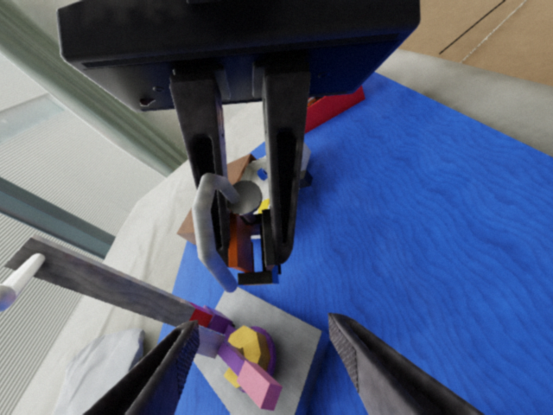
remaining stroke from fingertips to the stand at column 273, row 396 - 4.3 cm
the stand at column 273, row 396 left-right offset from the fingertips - 0.5 cm right
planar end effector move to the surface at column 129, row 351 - 22.5 cm left and 21.4 cm down
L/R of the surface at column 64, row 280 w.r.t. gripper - left
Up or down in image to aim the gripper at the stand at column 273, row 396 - down
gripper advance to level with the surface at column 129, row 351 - 26.1 cm
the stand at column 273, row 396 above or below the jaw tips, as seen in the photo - below
